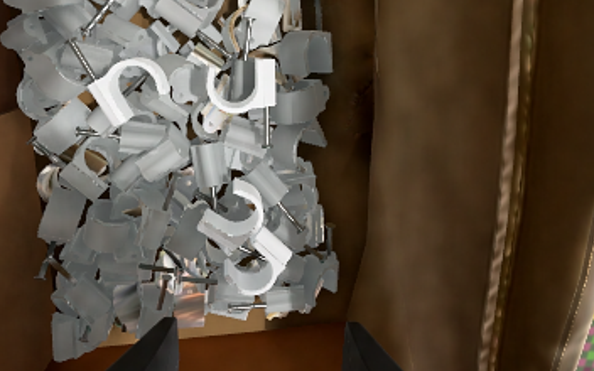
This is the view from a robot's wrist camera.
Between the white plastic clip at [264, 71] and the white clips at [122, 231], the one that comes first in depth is the white plastic clip.
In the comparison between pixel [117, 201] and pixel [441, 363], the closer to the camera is pixel [441, 363].
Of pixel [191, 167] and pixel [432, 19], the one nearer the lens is pixel [432, 19].
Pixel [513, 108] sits 3.3 inches from the camera.
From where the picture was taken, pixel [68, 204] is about 6.5 inches away.
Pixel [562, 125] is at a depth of 3.2 inches.
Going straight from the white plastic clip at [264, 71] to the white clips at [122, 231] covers 3.2 inches.
